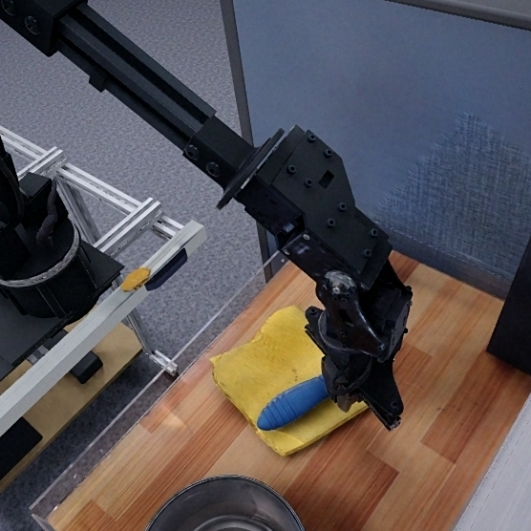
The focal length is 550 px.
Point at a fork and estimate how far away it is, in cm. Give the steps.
Pixel: (313, 392)
Opposite edges: (284, 391), (298, 417)
Apparent size = sqrt((298 - 284)**2 + (417 - 391)**2) = 30 px
Real size ~ 2.4 cm
Distance from the camera = focal length * real size / apparent size = 550 * 2.4 / 30 = 44.0 cm
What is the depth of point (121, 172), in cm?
167.4
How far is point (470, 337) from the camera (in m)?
0.489
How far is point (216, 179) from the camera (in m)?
0.293
